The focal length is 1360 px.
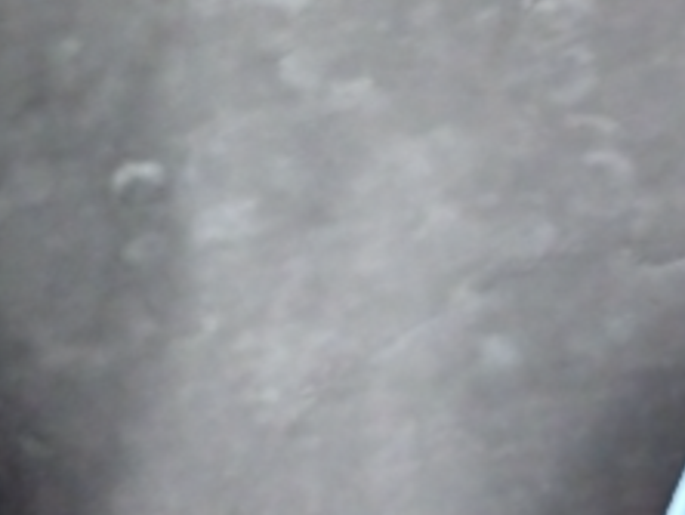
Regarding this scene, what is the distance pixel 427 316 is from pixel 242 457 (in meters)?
0.04

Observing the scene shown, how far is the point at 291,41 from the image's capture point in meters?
0.32

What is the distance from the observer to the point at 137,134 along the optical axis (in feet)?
1.04

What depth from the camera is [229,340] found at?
0.902 feet

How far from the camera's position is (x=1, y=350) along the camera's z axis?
0.962ft

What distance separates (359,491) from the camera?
246mm

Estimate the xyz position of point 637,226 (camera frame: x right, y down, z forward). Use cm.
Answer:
(5.5, -0.5, 26.0)

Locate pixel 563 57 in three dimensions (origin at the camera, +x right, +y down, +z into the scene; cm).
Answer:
(4.5, -4.1, 28.9)

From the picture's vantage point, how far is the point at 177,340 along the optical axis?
0.28 meters

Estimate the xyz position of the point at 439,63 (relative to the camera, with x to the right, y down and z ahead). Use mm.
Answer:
(21, -42, 299)

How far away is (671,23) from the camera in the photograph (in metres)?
0.28

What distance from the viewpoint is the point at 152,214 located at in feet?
0.99

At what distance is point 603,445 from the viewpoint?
23.7 cm
